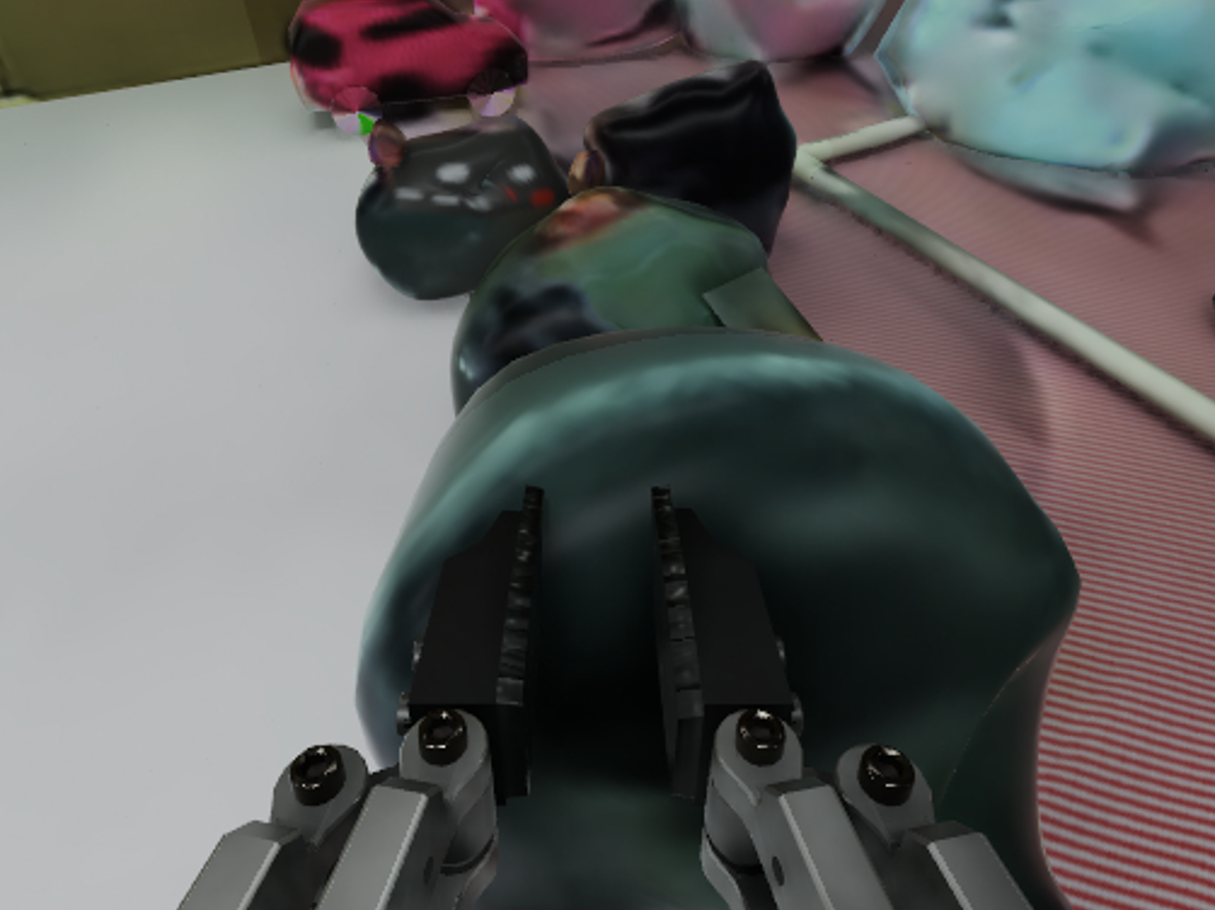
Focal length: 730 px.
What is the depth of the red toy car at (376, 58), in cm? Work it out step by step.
True size ≈ 23.8 cm
Edge pixels: (290, 67), (522, 44)
Size in the image = √((522 − 290)² + (67 − 44)²) = 233 px
Distance = focal length × true size ÷ size in the image = 730 × 23.8 ÷ 233 = 74.6 cm
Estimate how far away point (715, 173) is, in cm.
49.5
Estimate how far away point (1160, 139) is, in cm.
69.5
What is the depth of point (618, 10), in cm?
89.7
